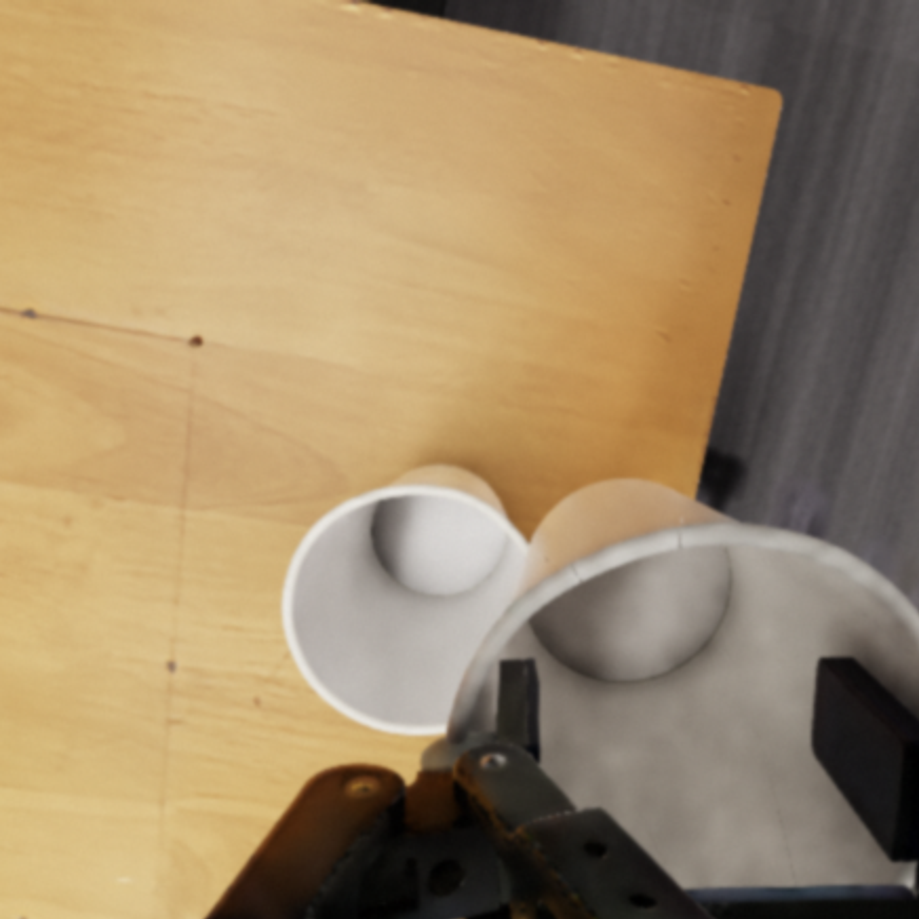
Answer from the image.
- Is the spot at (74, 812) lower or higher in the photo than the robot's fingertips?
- The spot at (74, 812) is lower in the photo.
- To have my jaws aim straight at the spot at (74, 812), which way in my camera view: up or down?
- Should be down.
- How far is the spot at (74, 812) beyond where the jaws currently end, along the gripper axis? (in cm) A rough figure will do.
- 21cm or so.
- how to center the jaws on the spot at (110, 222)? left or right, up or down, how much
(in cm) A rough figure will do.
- 20cm left and 11cm up, roughly.
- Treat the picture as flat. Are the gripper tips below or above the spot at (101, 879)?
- The gripper tips appear above the spot at (101, 879) in the picture.
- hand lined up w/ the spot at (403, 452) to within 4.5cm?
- No.
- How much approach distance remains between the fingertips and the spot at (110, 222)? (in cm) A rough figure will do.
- That'd be 21cm.
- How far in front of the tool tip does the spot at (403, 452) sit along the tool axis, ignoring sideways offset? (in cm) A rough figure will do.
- Roughly 21cm.
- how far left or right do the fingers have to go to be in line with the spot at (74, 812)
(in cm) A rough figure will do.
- For the spot at (74, 812): 25cm left.
